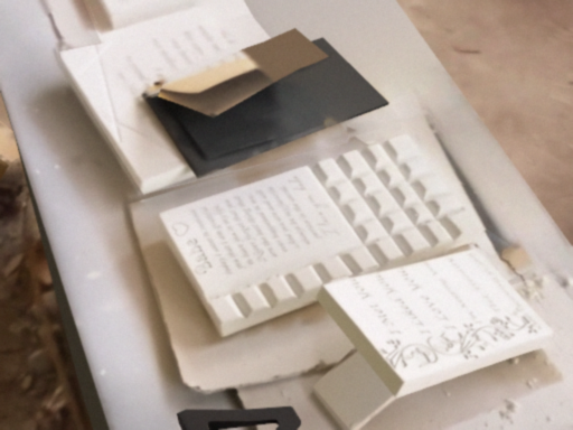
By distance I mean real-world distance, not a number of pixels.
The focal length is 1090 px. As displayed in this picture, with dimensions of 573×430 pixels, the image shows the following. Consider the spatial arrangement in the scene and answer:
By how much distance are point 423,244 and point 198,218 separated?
214 millimetres

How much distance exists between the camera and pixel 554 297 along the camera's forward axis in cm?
101.2

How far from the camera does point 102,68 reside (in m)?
1.163

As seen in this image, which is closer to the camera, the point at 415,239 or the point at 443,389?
the point at 443,389

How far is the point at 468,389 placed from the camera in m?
0.948

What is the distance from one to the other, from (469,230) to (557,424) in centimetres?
20.6

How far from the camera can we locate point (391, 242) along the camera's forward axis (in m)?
1.027

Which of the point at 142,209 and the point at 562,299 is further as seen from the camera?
the point at 142,209

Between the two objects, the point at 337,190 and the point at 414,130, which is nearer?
the point at 337,190

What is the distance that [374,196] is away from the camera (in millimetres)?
1068

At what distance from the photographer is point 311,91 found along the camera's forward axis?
3.779ft

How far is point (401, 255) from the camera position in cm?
101.3

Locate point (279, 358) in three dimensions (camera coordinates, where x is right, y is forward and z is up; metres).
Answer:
(-0.006, 0.959, -0.126)

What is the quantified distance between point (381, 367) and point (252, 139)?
332mm

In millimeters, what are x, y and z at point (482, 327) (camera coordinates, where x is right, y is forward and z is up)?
(167, 930, -96)

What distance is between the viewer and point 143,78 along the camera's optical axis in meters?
1.156

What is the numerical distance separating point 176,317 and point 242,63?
0.303 meters

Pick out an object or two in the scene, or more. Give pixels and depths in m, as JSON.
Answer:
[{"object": "small white plaque", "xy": [412, 351], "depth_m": 0.873}]
